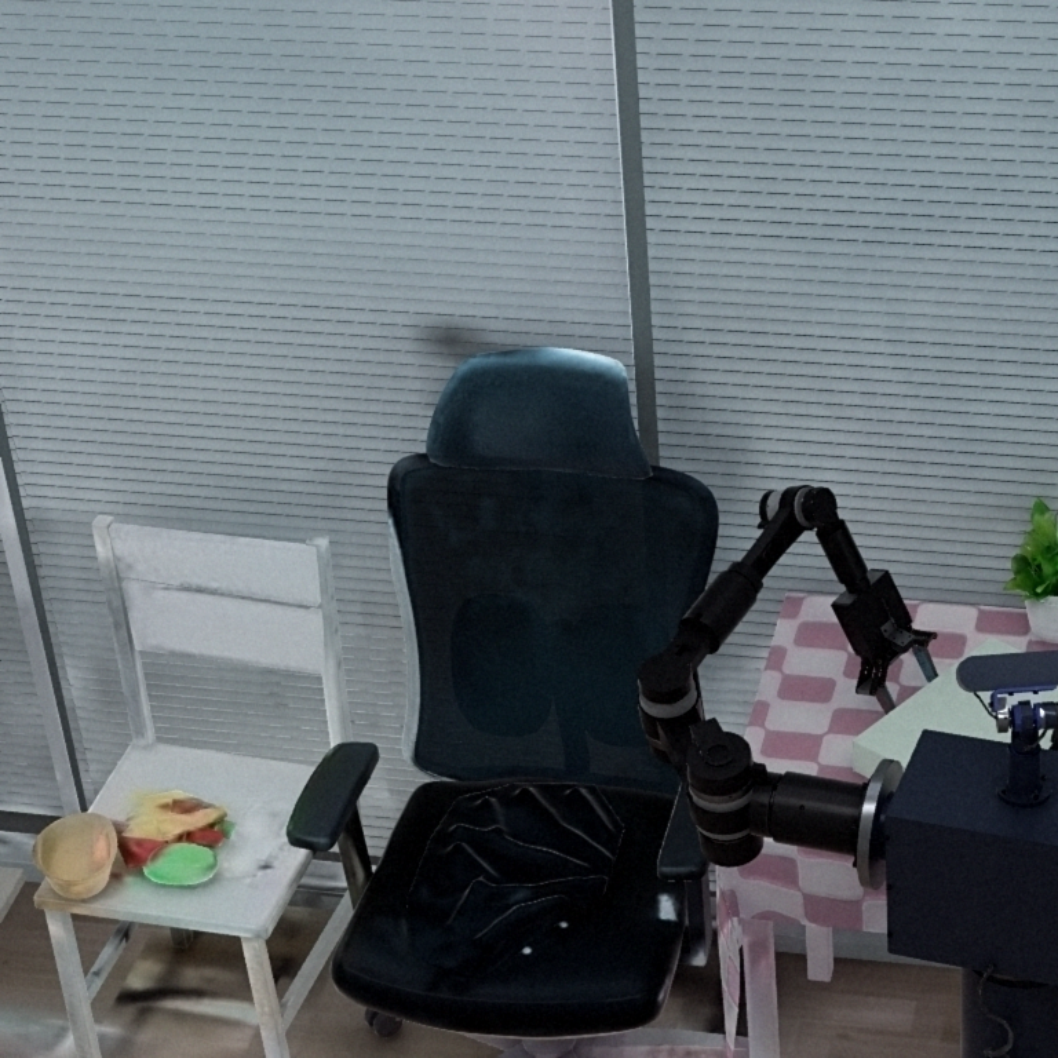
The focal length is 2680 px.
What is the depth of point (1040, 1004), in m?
3.39
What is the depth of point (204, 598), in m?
4.34
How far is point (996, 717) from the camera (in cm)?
324.0
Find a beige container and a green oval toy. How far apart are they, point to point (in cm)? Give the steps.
Beige container: at (79, 856), depth ≈ 430.9 cm
Green oval toy: at (168, 858), depth ≈ 421.8 cm
Offset across the image ≈ 16.2 cm
Depth offset = 430.9 - 421.8 = 9.1 cm
Total distance = sqrt(offset across the image^2 + depth offset^2) = sqrt(16.2^2 + 9.1^2) = 18.6 cm
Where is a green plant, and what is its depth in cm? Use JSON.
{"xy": [1055, 620], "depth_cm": 407.7}
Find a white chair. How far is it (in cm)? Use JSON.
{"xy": [179, 617], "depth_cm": 438.2}
